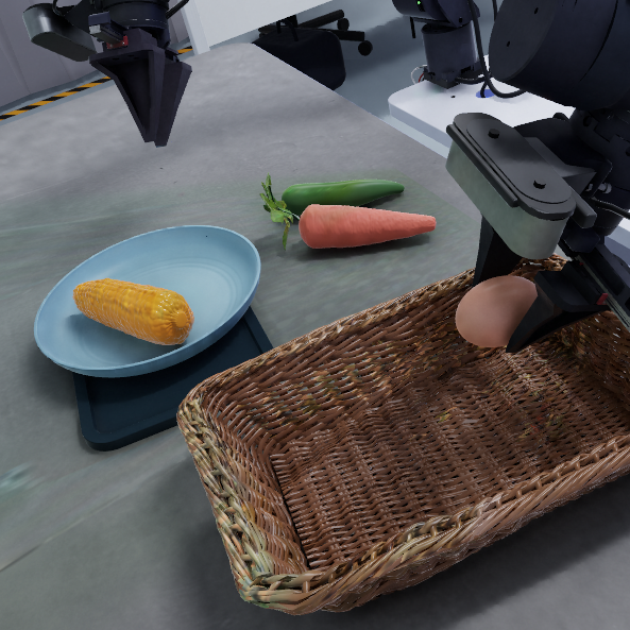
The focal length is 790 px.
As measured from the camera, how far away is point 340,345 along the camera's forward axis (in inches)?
21.58

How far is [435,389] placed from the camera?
0.552 metres

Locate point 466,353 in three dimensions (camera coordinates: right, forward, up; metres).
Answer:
(0.111, 0.572, -0.028)

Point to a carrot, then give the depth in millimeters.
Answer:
(374, 226), 719 millimeters

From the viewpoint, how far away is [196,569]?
1.624ft

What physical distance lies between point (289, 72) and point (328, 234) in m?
0.502

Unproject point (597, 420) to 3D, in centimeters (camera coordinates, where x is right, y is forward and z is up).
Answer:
(18.1, 49.8, -6.7)

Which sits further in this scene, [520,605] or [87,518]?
[87,518]

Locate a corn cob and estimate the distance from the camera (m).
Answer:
[118,312], 0.652 m

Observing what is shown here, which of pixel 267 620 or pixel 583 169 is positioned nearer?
pixel 583 169

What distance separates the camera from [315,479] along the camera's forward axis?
51.1cm

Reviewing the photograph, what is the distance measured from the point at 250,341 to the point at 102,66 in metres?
0.280

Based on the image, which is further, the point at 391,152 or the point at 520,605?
the point at 391,152

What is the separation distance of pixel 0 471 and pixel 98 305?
15.2cm

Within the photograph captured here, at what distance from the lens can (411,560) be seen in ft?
1.270

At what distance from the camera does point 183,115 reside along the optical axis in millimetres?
1103

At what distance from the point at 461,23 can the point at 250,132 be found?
288 mm

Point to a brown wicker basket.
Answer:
(421, 555)

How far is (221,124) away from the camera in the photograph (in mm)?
1048

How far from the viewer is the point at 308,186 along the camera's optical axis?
2.608 feet
